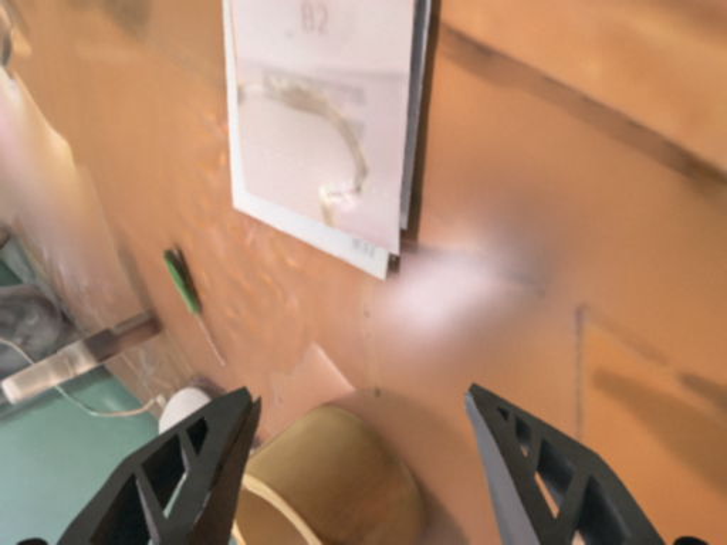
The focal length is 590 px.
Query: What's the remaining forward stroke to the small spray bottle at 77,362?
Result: about 8.1 inches
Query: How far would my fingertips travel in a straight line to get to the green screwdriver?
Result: about 10.1 inches
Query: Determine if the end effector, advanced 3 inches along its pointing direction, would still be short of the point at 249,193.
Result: yes
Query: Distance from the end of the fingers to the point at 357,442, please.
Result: about 6.3 inches
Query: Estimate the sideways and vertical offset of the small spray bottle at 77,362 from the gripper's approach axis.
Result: left: 7.7 inches, down: 5.5 inches
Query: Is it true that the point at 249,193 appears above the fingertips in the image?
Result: yes
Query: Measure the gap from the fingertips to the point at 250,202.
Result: about 6.7 inches
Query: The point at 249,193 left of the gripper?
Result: yes
